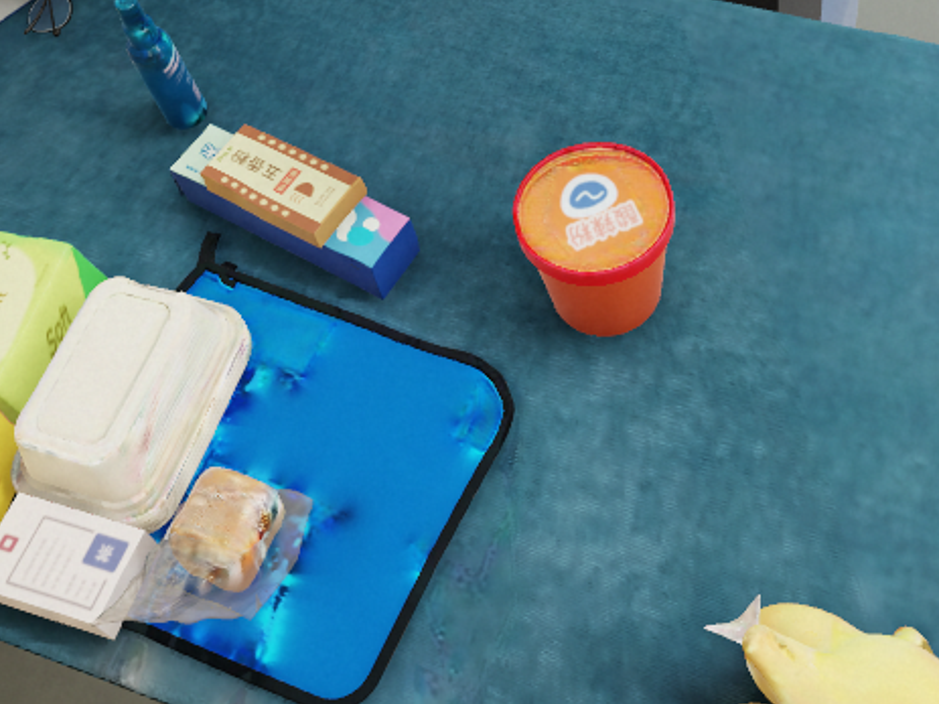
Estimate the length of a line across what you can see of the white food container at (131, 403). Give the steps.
Physical size ≈ 12.8 cm
Edge pixels: (51, 363), (208, 442)
Size in pixels = √((208 - 51)² + (442 - 363)²) = 176 px
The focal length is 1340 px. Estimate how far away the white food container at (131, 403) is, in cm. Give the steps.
Distance = focal length × physical size / size in pixels = 1340 × 12.8 / 176 = 97.5 cm
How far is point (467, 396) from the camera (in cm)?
101.8
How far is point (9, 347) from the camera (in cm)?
100.1
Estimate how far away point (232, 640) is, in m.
0.926
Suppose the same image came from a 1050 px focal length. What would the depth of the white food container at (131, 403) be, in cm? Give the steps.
Distance = focal length × physical size / size in pixels = 1050 × 12.8 / 176 = 76.4 cm
